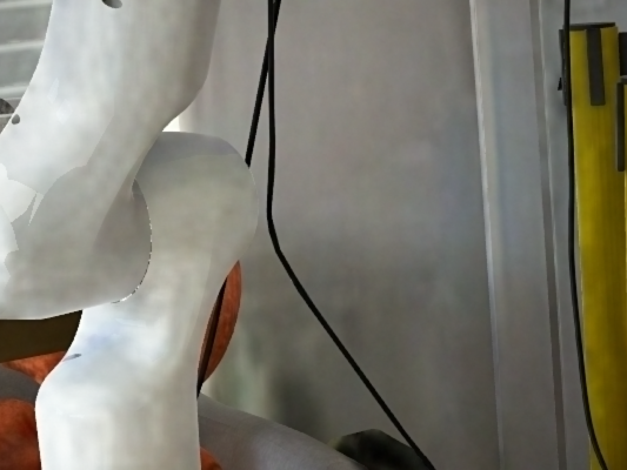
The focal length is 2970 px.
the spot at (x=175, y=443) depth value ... 2.0 m
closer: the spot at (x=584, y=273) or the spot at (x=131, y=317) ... the spot at (x=131, y=317)
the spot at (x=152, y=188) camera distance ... 2.0 m
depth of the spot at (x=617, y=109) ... 3.2 m
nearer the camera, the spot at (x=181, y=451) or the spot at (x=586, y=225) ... the spot at (x=181, y=451)
